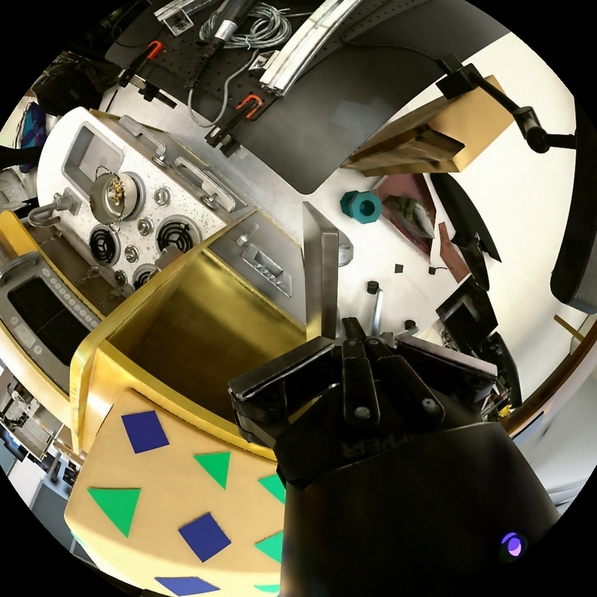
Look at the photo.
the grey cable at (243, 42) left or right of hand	left
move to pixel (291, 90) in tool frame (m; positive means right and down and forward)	[-0.055, -0.312, 0.212]
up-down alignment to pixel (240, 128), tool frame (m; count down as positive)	-0.243
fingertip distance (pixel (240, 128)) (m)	0.355
